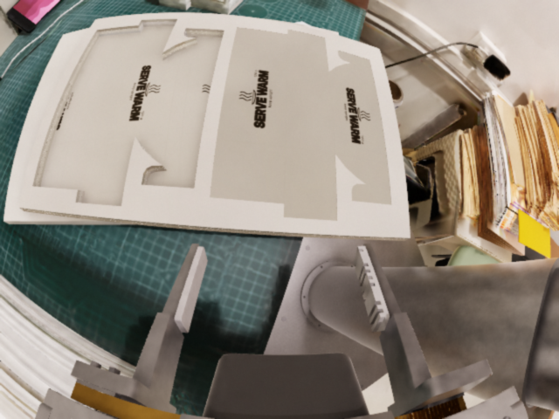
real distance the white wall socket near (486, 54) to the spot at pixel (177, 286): 0.903 metres
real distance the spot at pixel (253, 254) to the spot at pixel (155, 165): 0.120 metres
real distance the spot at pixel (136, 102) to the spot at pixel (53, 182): 0.120 metres
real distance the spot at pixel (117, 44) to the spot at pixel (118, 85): 0.076 metres
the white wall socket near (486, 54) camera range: 0.471 metres
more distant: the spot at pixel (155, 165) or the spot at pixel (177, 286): the spot at pixel (155, 165)
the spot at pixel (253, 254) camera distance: 0.231 metres
